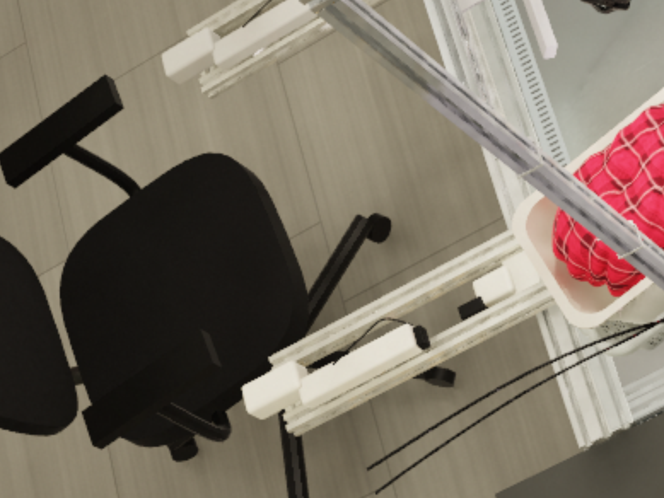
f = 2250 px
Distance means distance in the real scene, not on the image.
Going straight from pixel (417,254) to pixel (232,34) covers 0.84m.
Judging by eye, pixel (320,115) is 4.64m from the camera.
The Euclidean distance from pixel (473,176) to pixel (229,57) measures 0.83m.
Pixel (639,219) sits 2.97m from the camera.
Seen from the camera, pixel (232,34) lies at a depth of 3.71m.
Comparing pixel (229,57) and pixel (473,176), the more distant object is pixel (473,176).
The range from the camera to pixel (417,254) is 4.39m.
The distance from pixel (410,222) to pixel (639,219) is 1.47m.
